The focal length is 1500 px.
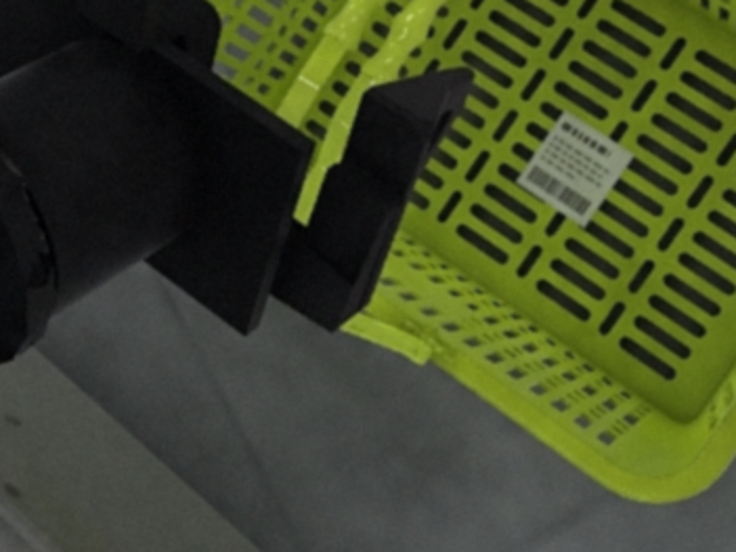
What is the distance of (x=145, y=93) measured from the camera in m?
0.363

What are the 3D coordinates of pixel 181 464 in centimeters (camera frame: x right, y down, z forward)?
(-10.7, 10.8, 85.7)

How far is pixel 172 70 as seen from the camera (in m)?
0.366

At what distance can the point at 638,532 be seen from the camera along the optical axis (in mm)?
786

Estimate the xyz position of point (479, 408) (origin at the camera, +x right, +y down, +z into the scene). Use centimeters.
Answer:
(6.0, 7.1, 81.4)

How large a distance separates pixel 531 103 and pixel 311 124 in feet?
0.420

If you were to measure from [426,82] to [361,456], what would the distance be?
17.87 inches

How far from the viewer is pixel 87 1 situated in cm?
35.0

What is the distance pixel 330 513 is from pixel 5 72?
473 millimetres

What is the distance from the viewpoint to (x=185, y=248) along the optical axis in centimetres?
39.4

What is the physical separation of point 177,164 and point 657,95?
0.481 metres

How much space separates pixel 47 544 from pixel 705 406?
0.350 meters

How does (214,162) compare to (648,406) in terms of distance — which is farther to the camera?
(648,406)

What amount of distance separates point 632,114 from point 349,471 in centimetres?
24.8

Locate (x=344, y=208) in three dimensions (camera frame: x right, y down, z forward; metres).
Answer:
(-0.006, -0.017, 0.385)

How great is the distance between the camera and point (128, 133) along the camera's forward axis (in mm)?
355

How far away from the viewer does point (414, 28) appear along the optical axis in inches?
19.78

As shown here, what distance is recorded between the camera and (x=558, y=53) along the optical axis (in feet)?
2.689

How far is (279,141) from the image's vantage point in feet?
1.169
